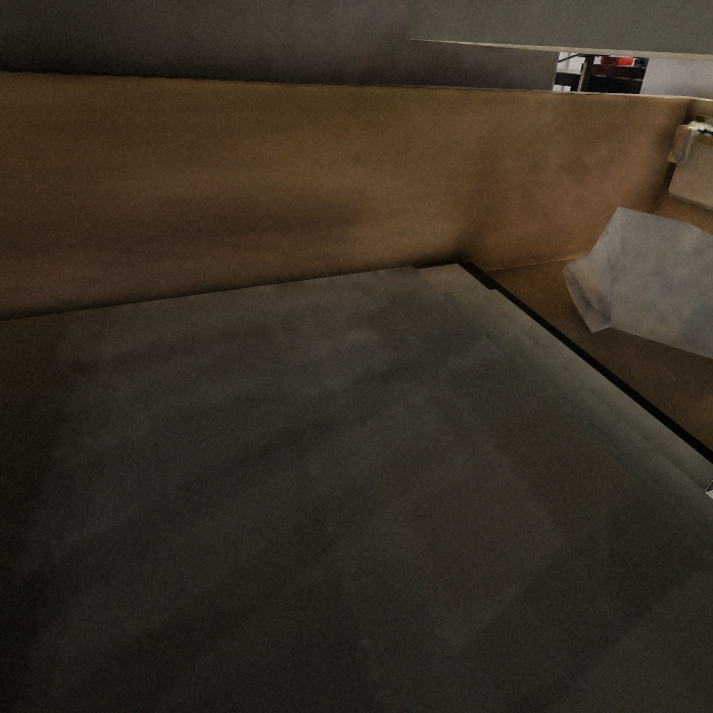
The white crumpled paper at x=673, y=274 sits 14.0 centimetres from the camera.
From the lens, the surface at x=510, y=337 is about 14.3 centimetres away.
Of the surface at x=146, y=597 and the surface at x=311, y=392, the one in front from the camera's view is the surface at x=146, y=597.
